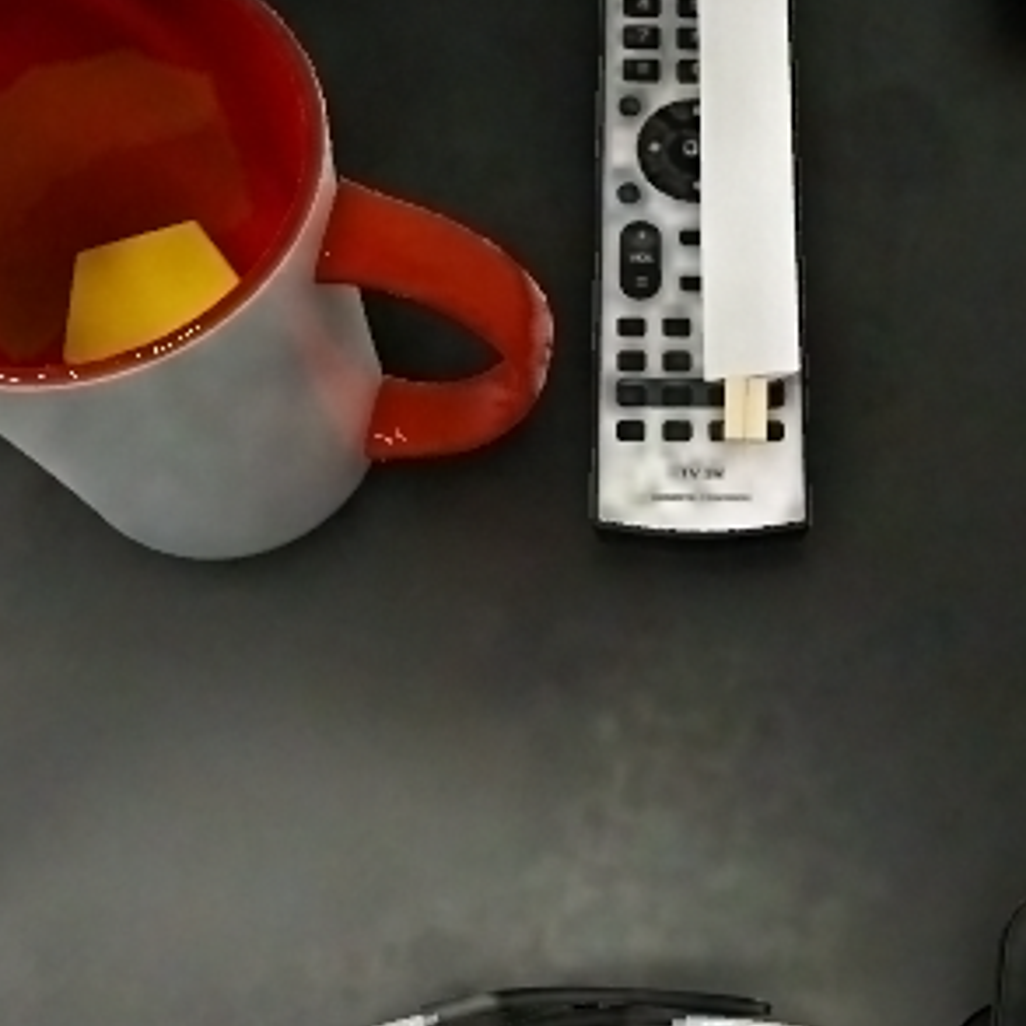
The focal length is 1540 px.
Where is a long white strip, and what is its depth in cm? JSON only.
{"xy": [747, 232], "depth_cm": 36.2}
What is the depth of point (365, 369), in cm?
33.7
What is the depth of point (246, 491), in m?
0.319
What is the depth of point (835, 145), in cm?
40.2
